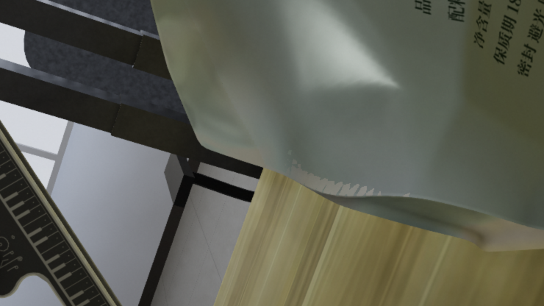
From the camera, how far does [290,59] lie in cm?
28.8

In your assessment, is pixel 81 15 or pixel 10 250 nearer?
pixel 10 250

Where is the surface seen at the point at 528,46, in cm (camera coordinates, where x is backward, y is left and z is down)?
(-28.5, -10.1, -4.2)

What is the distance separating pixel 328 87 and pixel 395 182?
44 millimetres

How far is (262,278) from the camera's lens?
734 millimetres

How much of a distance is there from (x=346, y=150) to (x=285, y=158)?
0.024 meters

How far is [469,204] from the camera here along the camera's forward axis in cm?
27.2

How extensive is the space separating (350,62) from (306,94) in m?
0.024

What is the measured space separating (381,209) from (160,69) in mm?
679

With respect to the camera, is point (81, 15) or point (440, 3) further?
point (81, 15)

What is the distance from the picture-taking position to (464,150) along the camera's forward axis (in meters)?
0.267

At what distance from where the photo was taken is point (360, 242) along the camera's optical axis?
0.547 m

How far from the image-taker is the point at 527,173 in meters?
0.276

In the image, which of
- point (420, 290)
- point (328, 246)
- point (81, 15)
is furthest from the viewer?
point (81, 15)

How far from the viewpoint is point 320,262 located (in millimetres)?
608

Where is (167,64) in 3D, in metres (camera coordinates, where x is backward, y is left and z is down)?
(-0.276, 0.040, -0.034)

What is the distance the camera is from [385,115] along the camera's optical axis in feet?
0.879

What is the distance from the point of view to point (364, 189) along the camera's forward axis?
287 millimetres

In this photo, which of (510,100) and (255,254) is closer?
(510,100)

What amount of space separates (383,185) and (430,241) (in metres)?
0.186

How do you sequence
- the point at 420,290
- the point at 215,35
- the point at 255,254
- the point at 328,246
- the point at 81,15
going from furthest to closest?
the point at 81,15 → the point at 255,254 → the point at 328,246 → the point at 420,290 → the point at 215,35

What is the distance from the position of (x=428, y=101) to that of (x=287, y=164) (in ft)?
0.204

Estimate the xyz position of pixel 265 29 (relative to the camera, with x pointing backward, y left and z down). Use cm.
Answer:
(-29.0, 0.3, -4.9)
